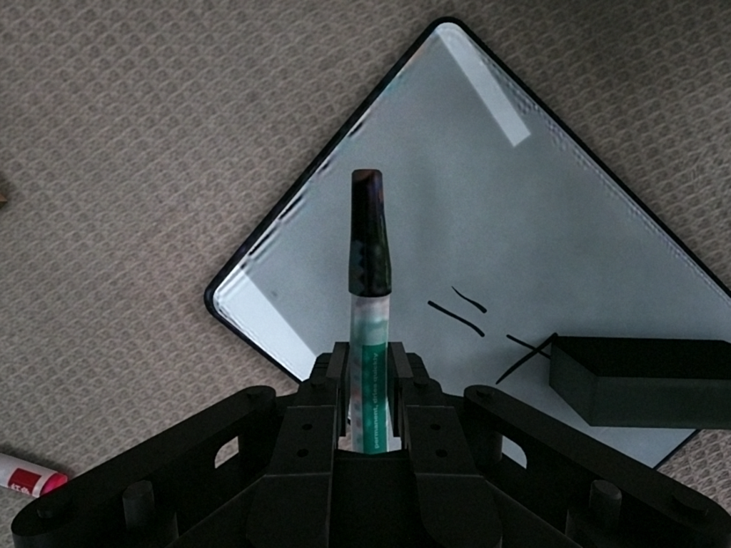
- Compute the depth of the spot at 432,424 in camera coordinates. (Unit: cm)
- 8.3 centimetres
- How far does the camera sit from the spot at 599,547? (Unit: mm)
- 66 millimetres
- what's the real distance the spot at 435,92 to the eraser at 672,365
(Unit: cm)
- 19.2 centimetres
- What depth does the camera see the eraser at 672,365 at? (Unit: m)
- 0.184 metres
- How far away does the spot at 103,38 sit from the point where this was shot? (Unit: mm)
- 203 millimetres
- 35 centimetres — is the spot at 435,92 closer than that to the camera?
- yes
